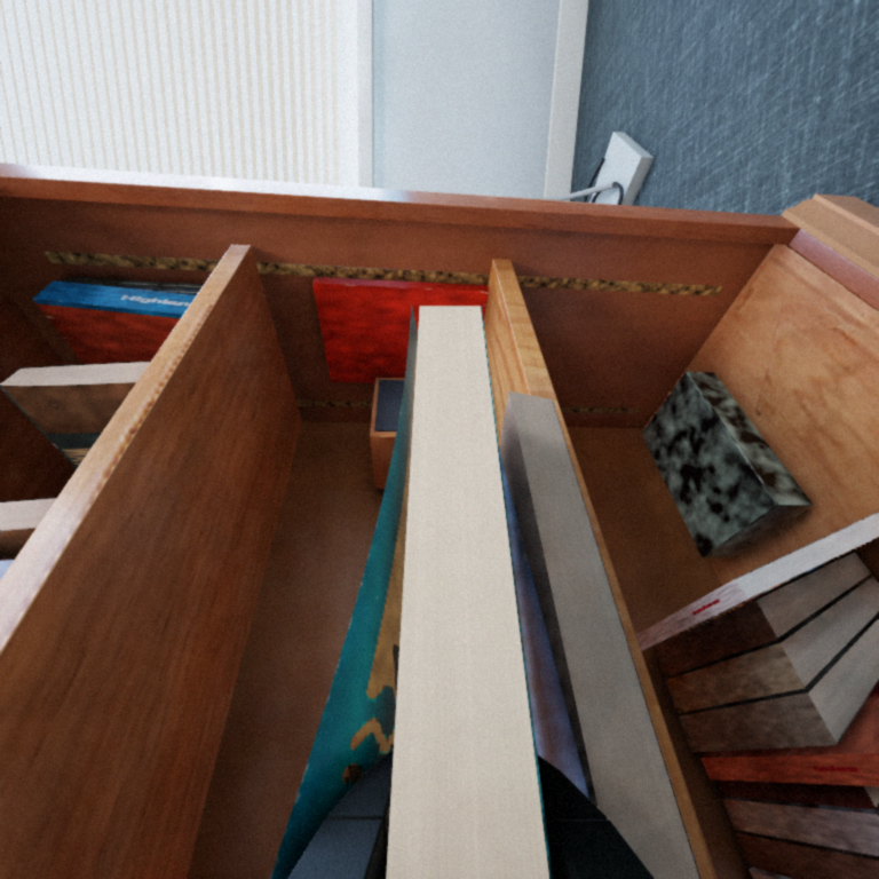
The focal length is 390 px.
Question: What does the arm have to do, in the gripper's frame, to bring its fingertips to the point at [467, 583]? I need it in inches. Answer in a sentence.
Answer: Travel 0.1 inches right, 1.7 inches up and 0.3 inches forward.

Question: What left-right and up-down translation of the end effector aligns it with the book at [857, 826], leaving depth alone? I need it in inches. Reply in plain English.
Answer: 11.7 inches right and 8.4 inches down to line up with the book at [857, 826].

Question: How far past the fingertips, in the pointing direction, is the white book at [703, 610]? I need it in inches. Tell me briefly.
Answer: 8.6 inches or so.

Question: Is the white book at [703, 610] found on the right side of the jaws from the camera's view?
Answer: Yes.

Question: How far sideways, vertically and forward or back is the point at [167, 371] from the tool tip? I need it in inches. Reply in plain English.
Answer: 8.7 inches left, 4.5 inches up and 8.8 inches forward from the fingertips.

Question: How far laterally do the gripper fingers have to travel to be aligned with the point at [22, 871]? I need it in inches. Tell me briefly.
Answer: For the point at [22, 871]: 8.4 inches left.

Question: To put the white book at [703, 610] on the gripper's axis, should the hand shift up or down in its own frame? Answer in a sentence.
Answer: In the tool frame, the vertical direction toward the white book at [703, 610] is down.

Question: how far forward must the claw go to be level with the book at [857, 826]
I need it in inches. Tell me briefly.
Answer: Roughly 6.5 inches.

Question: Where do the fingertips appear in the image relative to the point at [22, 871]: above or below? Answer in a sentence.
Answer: In the image, the fingertips are above the point at [22, 871].

